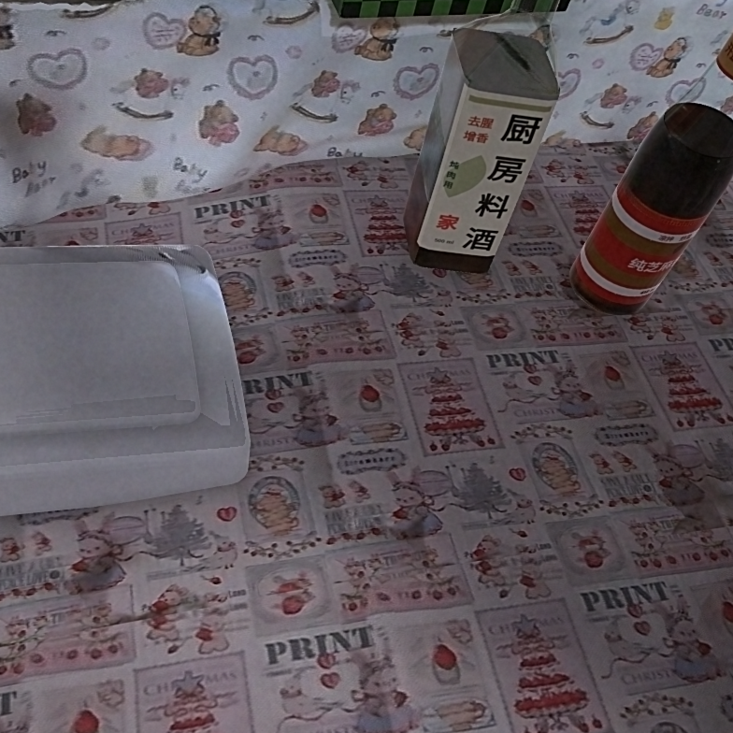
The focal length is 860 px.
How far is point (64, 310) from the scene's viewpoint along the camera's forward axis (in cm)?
51.9

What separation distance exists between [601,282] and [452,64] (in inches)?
7.69

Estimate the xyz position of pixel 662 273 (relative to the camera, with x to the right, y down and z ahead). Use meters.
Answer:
(0.211, -0.067, 0.625)

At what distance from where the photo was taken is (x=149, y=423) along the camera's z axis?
0.491 meters

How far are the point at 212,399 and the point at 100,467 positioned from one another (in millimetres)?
76

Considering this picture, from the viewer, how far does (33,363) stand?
491 millimetres

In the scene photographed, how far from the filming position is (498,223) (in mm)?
618

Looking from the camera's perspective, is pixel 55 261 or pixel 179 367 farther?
pixel 55 261

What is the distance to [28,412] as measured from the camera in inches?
18.54

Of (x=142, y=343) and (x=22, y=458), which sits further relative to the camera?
(x=142, y=343)

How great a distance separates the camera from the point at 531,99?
531 millimetres

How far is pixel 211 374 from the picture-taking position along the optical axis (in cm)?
52.4

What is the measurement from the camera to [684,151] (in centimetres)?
54.2

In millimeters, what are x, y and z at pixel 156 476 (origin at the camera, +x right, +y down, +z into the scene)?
(-123, 64, 499)

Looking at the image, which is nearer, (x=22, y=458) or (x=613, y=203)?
(x=22, y=458)

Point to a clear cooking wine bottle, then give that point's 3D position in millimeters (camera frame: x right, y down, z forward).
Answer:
[469,150], at (67, -141, 563)

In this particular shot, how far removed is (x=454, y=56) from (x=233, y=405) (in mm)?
261

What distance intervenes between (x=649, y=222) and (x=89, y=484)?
0.396m
